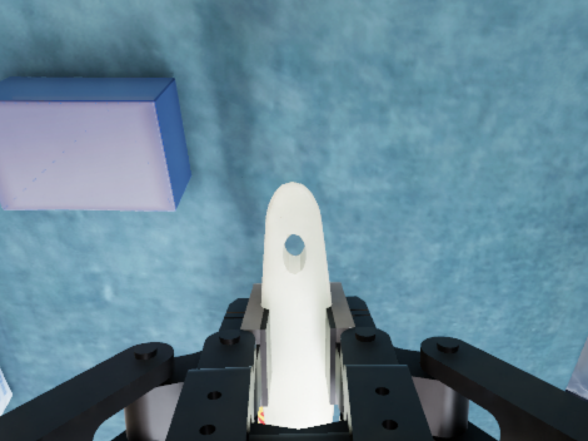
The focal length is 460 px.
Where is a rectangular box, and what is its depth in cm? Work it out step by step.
Position in the image: (20, 123)
Edge pixels: (75, 208), (76, 77)
Apparent size = sqrt((76 - 75)^2 + (208 - 77)^2) = 131 px
True size: about 6.3 cm
Depth = focal length * true size / apparent size = 460 * 6.3 / 131 = 22.1 cm
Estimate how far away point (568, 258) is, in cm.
29.8
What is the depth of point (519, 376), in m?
0.095
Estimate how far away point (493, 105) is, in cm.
24.5
